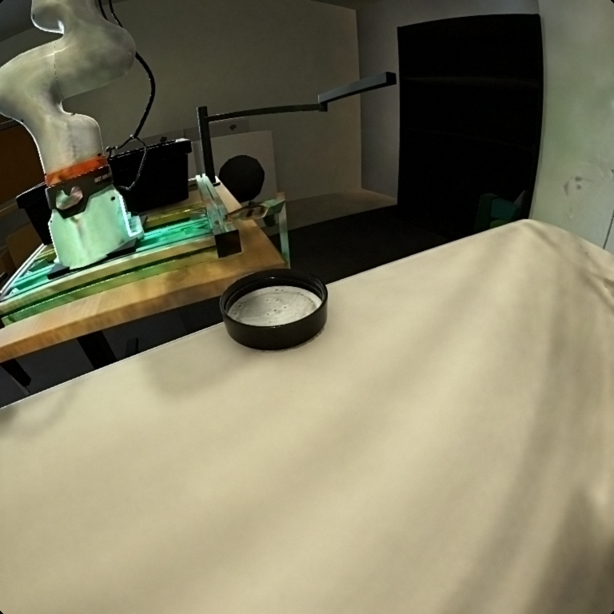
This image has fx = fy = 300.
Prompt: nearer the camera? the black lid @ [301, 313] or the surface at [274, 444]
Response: surface at [274, 444]

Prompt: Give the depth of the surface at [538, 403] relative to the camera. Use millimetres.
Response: 88

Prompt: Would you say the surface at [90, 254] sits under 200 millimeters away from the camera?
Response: nope

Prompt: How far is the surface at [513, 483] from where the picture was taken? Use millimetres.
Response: 66

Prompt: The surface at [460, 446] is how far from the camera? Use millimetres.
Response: 80

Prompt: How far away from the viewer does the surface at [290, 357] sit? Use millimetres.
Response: 120

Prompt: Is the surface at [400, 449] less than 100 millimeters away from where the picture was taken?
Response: yep

